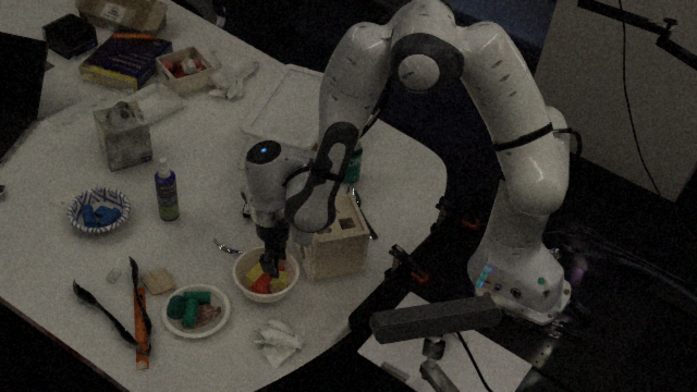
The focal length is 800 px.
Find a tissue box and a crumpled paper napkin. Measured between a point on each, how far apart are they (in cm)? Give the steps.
Tissue box: at (126, 127), depth ≈ 206.8 cm
Crumpled paper napkin: at (274, 347), depth ≈ 176.1 cm
Difference across the image ≈ 65.6 cm
Depth difference = 206.8 - 176.1 = 30.7 cm
Distance = √(difference across the image² + depth difference²) = √(65.6² + 30.7²) = 72.4 cm
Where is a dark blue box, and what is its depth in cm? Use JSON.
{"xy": [132, 59], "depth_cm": 242.3}
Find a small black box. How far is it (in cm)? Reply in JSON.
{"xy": [75, 38], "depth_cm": 244.7}
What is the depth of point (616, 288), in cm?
179.2
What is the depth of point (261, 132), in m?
2.10
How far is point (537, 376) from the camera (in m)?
1.61
